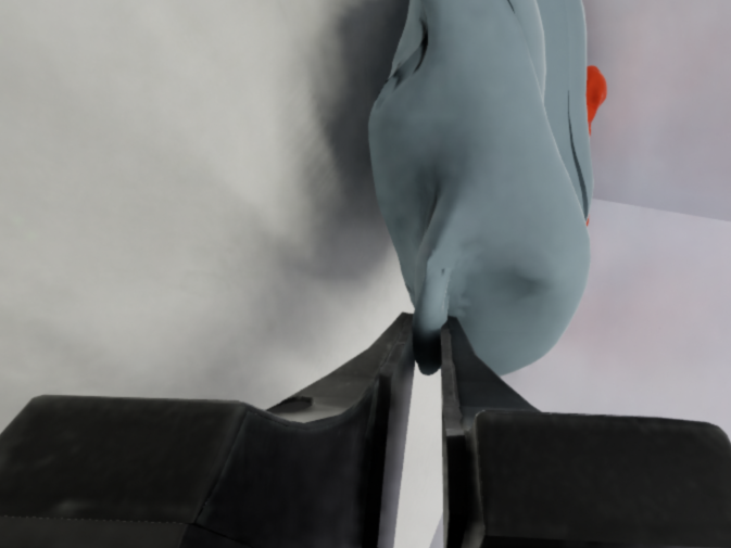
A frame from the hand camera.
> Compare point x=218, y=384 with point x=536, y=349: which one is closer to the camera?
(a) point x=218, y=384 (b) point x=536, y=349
b
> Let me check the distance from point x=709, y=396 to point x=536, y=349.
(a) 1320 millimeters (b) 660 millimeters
b
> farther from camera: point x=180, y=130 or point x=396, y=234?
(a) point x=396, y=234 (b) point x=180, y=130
a
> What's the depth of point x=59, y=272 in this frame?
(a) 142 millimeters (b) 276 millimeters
a
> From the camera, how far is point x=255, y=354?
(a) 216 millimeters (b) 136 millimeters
a
